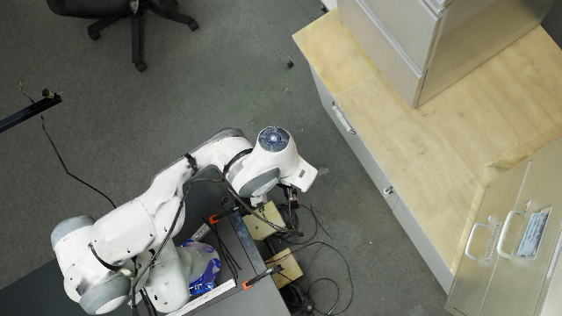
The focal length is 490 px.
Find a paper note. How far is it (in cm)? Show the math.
Position in the image: (534, 235)
Endpoints: (524, 254), (540, 213)
Apparent size = √((540 - 524)² + (254 - 213)²) = 44 px
Physical size ≈ 7.4 cm
Depth = focal length · physical size / apparent size = 490 · 7.4 / 44 = 82.4 cm
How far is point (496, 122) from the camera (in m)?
1.48
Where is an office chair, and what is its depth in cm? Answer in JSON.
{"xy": [76, 10], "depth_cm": 234.5}
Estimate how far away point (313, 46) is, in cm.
163.1
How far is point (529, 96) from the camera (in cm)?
147.5
